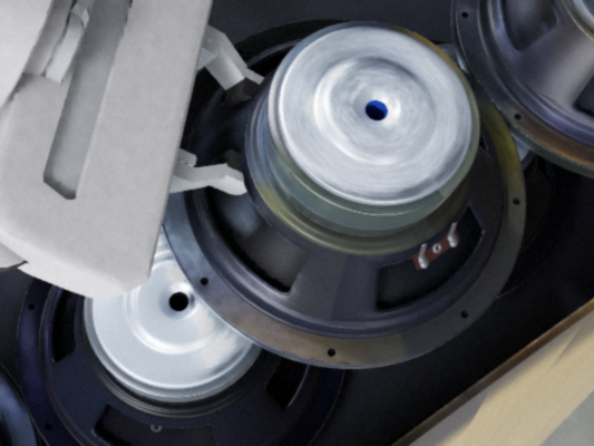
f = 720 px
Checking the point at (x=300, y=106) against the point at (x=493, y=194), the farther from the camera turns out to be the point at (x=493, y=194).
The direct distance between the point at (x=396, y=370) and the point at (x=269, y=253) works out to 6.1 inches.
The distance from the point at (x=575, y=343) to the point at (x=297, y=185) is 9.4 inches.
Along the viewing axis, the point at (x=396, y=370) lies beyond the point at (x=269, y=253) by 4.2 inches.
The real-world distance between the point at (x=300, y=106) and the point at (x=90, y=116) is approximately 3.6 inches.
